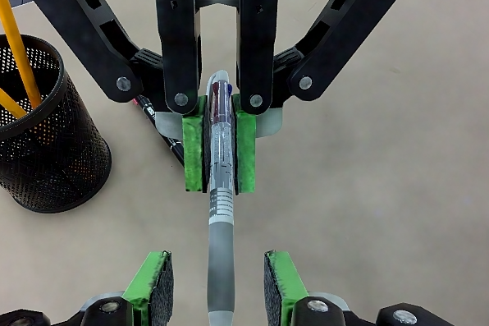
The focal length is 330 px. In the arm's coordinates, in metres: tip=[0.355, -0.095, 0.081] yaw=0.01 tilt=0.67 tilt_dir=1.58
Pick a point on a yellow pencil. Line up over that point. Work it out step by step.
Yellow pencil: at (18, 112)
Going straight down, the gripper lands at: (219, 282)
Offset right in the picture: about -0.137 m
Offset up in the picture: about 0.118 m
Picture right, in the arm's axes = (cos(yaw), sin(yaw)) = (cos(0.01), sin(0.01)) = (1.000, 0.010)
Picture up, in the arm's axes = (-sin(yaw), cos(yaw)) = (-0.010, 1.000)
Move = offset right * picture right + offset up * picture up = -0.137 * (1.000, 0.010) + 0.118 * (-0.010, 1.000) = (-0.138, 0.117) m
New position = tip + move = (0.355, -0.095) + (-0.138, 0.117) = (0.217, 0.022) m
Distance to move = sqrt((-0.138)^2 + 0.117^2) = 0.181 m
Lined up already (within 0.02 m)? 0.181 >= 0.02, so no
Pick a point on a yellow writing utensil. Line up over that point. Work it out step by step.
Yellow writing utensil: at (15, 36)
Going straight down, the gripper lands at: (219, 282)
Offset right in the picture: about -0.127 m
Offset up in the picture: about 0.145 m
Picture right, in the arm's axes = (cos(yaw), sin(yaw)) = (cos(0.01), sin(0.01)) = (1.000, 0.010)
Picture up, in the arm's axes = (-sin(yaw), cos(yaw)) = (-0.010, 1.000)
Move = offset right * picture right + offset up * picture up = -0.127 * (1.000, 0.010) + 0.145 * (-0.010, 1.000) = (-0.128, 0.144) m
New position = tip + move = (0.355, -0.095) + (-0.128, 0.144) = (0.227, 0.049) m
Distance to move = sqrt((-0.128)^2 + 0.144^2) = 0.193 m
Lined up already (within 0.02 m)? 0.193 >= 0.02, so no
